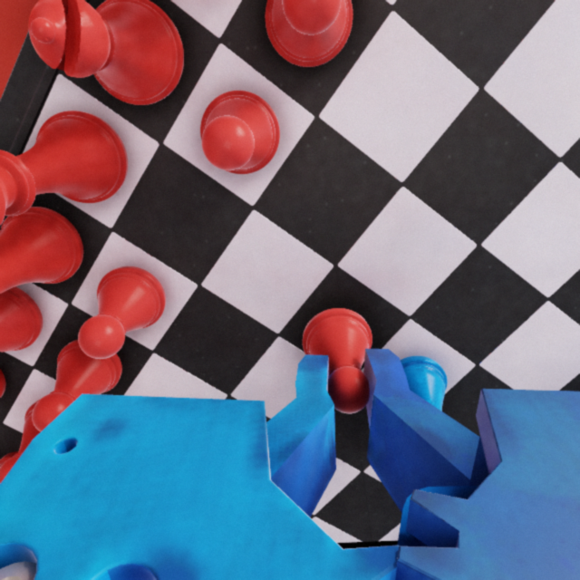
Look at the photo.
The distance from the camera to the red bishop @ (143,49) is 7.1 centimeters.
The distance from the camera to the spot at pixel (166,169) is 8.9 centimeters.
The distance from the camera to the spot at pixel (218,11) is 7.7 centimeters.
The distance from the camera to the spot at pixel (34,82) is 8.3 centimeters.
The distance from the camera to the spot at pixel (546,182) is 8.8 centimeters.
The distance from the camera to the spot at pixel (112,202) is 9.1 centimeters.
